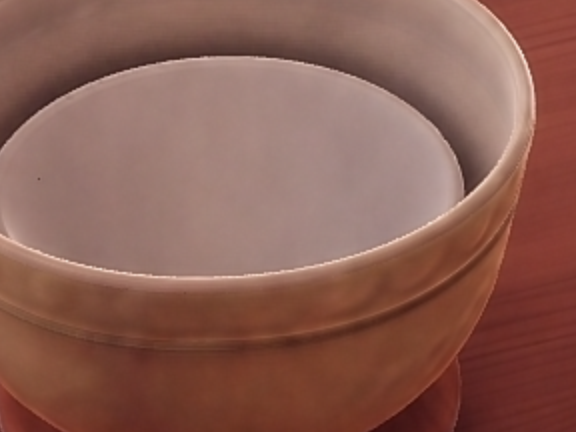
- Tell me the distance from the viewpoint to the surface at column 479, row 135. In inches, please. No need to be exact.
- Close to 34 inches.
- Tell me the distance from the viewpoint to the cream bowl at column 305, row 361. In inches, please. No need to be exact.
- Close to 31 inches.
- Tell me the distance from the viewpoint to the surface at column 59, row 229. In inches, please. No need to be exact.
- Close to 34 inches.
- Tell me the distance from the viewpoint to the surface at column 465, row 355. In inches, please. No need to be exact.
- Close to 35 inches.
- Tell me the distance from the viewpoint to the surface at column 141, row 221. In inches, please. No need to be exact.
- Close to 34 inches.
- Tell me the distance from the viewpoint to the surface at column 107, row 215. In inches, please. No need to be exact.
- Close to 34 inches.
